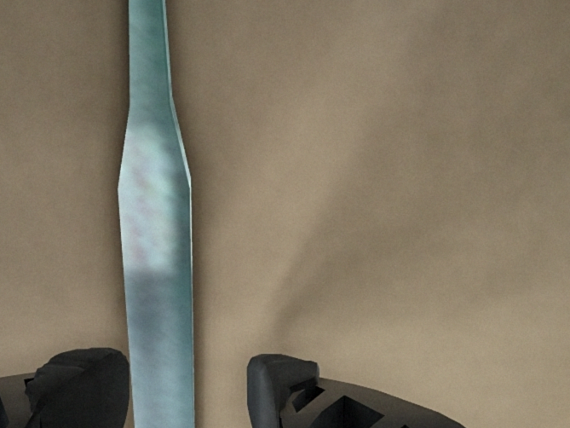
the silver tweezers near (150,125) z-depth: 11.9 cm
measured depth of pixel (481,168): 13.0 cm
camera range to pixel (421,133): 12.7 cm
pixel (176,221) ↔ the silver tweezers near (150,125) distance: 1.4 cm
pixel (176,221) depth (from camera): 12.5 cm
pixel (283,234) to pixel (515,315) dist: 3.8 cm
